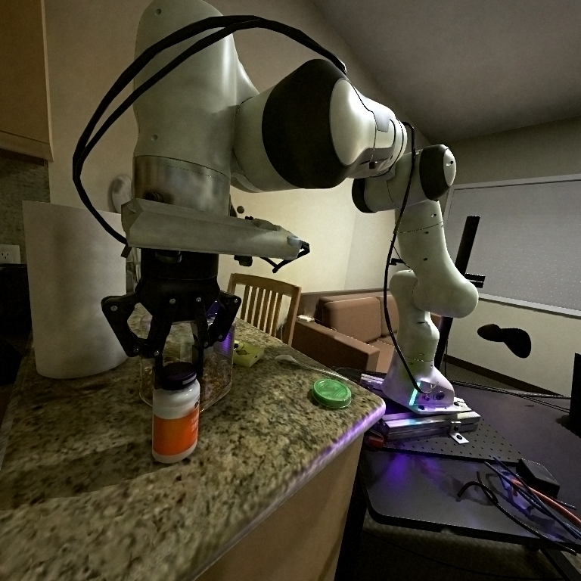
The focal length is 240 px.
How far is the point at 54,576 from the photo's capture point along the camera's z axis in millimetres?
178

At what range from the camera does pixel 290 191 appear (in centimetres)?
170.4

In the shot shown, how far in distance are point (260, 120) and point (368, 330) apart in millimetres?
2031

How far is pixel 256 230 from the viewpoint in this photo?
0.196 meters

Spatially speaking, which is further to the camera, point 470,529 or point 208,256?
point 470,529

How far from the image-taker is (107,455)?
0.902ft

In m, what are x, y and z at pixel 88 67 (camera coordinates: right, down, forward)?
(-0.778, -0.857, 0.912)

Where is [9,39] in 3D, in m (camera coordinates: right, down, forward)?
(-0.705, -0.629, 0.595)

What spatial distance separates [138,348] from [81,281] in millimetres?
246

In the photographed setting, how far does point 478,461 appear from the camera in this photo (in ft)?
2.027

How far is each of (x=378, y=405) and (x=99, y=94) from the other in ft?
4.759

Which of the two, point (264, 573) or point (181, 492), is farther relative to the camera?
point (264, 573)

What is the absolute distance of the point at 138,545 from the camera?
0.201 meters

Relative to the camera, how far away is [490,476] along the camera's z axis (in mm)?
581

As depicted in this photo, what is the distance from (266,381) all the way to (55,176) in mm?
1151

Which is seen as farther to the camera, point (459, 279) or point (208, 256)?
point (459, 279)

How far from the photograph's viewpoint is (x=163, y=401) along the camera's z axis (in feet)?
0.848
